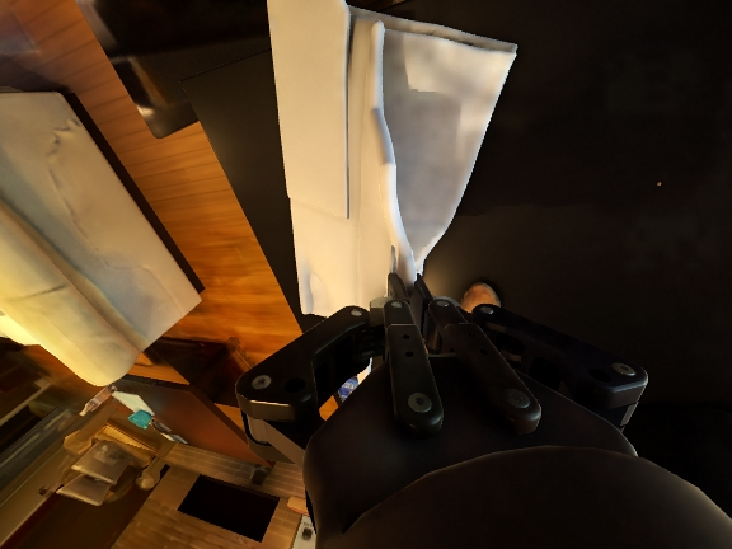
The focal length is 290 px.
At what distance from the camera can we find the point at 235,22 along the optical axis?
47.4 centimetres

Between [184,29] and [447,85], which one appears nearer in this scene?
[447,85]

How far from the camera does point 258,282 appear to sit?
1.547 m

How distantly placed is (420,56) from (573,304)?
241 millimetres

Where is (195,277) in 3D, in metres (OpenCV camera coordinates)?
(-0.968, 0.021, 1.654)

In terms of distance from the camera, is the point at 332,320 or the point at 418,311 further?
the point at 418,311

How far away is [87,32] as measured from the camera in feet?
3.347

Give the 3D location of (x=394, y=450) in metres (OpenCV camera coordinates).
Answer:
(0.007, 0.042, 0.068)

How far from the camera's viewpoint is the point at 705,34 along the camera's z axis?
14.7 centimetres

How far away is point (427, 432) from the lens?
0.068 meters

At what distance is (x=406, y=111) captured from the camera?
0.196 m

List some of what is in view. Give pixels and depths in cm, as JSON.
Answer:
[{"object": "white towel", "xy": [393, 94], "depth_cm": 19.2}]

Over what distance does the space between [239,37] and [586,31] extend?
1.756 feet

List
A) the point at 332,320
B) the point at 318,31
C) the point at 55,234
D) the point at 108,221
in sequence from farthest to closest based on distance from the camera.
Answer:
the point at 108,221, the point at 55,234, the point at 318,31, the point at 332,320

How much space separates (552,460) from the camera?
0.038 metres

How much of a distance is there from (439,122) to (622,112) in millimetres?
111

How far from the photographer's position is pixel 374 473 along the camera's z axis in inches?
2.48

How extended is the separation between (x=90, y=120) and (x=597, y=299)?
1799 millimetres
